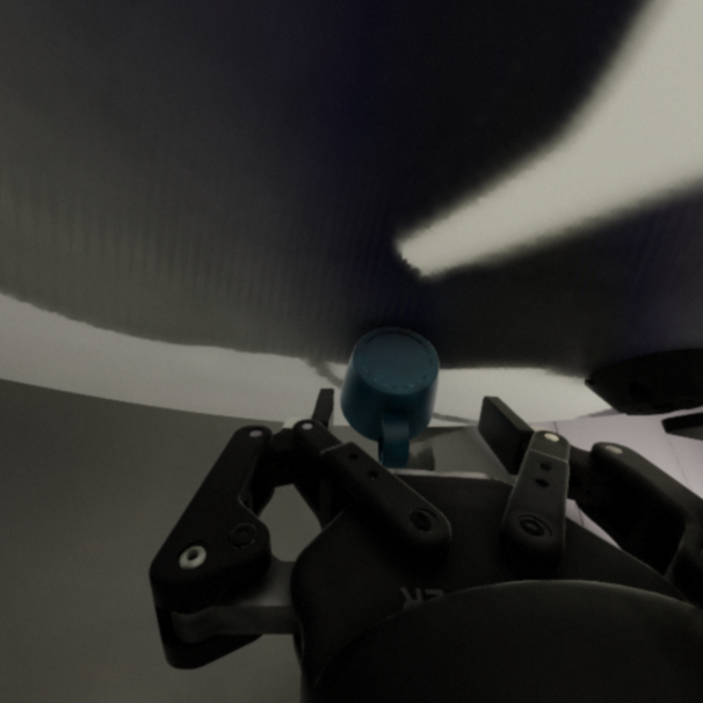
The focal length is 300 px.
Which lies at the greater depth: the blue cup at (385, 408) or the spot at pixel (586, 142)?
That would be the blue cup at (385, 408).
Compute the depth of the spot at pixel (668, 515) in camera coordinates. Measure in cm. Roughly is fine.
Approximately 8 centimetres.
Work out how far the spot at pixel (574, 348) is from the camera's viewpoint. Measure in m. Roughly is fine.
Depth: 0.19 metres.
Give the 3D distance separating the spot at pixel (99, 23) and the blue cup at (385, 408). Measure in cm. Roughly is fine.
About 15 centimetres apart.
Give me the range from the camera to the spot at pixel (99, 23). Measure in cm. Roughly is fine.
It's roughly 6 centimetres from the lens.
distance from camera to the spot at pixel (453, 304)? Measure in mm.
The spot at pixel (453, 304) sits about 149 millimetres away.
